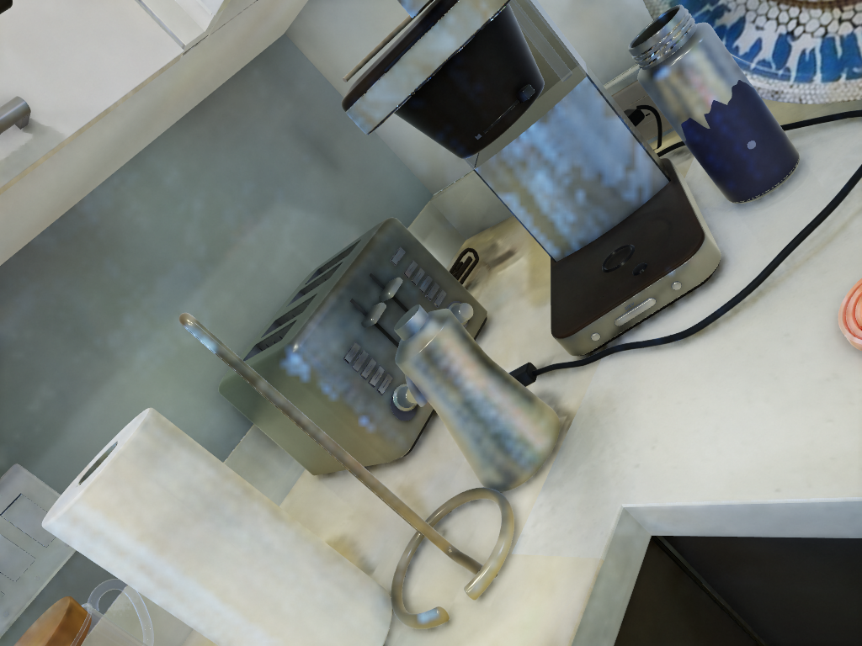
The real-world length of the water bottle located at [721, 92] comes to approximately 20.0cm.
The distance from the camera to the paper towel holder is 55.3cm.
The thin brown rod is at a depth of 62.2cm.
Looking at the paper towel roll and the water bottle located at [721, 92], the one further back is the water bottle.
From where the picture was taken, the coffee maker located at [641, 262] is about 67.3cm away.
